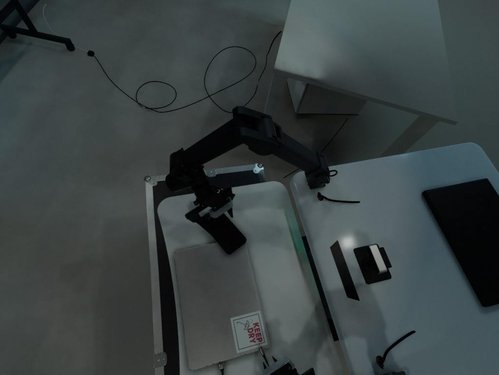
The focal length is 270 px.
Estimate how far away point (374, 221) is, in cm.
90.8
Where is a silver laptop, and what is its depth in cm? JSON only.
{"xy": [228, 285], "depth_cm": 82.9}
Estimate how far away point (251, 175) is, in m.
1.240
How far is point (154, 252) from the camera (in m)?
1.044
